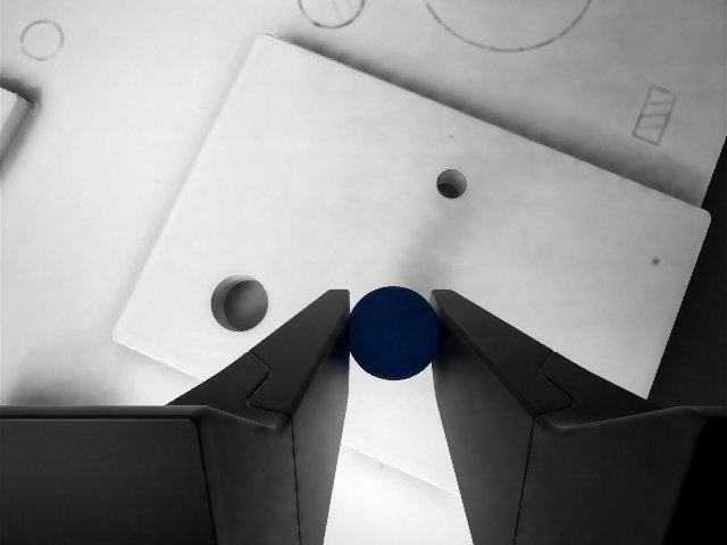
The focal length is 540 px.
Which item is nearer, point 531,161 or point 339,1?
point 531,161

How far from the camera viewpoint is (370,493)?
16.5 cm

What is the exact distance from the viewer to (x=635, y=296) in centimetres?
15.8

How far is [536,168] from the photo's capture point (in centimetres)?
16.3

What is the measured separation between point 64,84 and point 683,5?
213 mm

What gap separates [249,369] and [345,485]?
112 mm

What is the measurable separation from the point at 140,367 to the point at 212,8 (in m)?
0.124

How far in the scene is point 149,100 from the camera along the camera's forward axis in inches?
7.18

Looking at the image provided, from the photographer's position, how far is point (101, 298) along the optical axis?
174 mm

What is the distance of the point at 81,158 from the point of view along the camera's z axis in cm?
18.0

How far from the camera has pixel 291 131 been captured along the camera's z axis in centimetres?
16.6

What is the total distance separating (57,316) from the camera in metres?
0.173

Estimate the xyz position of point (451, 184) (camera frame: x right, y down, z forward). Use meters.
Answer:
(0.029, -0.029, 0.178)

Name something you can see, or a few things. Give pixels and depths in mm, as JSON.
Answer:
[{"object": "blue peg", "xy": [399, 321], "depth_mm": 92}]

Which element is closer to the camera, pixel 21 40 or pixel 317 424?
pixel 317 424

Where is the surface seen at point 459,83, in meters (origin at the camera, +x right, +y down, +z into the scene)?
(0.032, -0.064, 0.182)

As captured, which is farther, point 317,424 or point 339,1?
point 339,1

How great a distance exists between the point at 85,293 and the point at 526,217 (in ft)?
0.462
